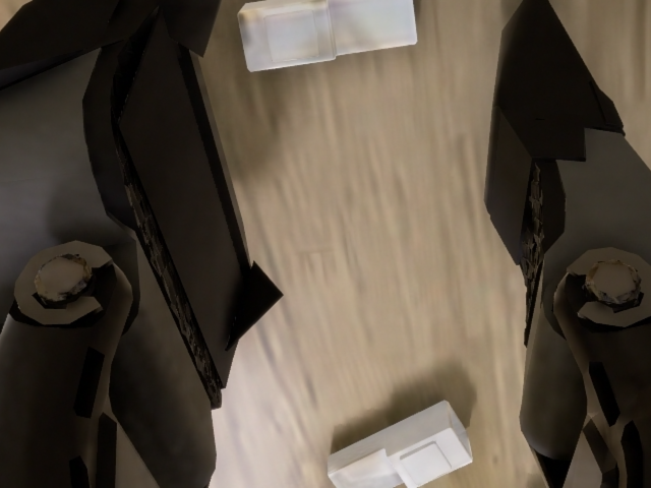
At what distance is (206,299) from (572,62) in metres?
0.056

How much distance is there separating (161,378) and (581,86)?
0.199ft

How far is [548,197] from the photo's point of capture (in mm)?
100

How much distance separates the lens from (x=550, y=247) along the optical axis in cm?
9.5

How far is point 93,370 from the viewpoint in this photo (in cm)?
7.7

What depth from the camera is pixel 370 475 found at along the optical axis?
166 millimetres

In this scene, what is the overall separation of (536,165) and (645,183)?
12mm

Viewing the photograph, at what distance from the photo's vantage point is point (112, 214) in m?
0.087

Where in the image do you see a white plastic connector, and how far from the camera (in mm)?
(393,461), 161 mm

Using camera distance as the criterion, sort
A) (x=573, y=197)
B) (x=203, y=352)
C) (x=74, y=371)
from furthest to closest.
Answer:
1. (x=203, y=352)
2. (x=573, y=197)
3. (x=74, y=371)

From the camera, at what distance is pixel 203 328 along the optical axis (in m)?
0.118

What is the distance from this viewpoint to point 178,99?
0.329ft

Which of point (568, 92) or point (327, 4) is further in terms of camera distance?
point (327, 4)

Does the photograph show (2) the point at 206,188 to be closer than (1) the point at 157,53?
No

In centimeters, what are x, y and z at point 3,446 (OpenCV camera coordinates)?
(-2.5, 1.6, 6.9)

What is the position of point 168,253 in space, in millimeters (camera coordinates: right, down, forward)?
(-18, 1, 103)

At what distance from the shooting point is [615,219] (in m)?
0.097

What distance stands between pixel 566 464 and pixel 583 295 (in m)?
0.031
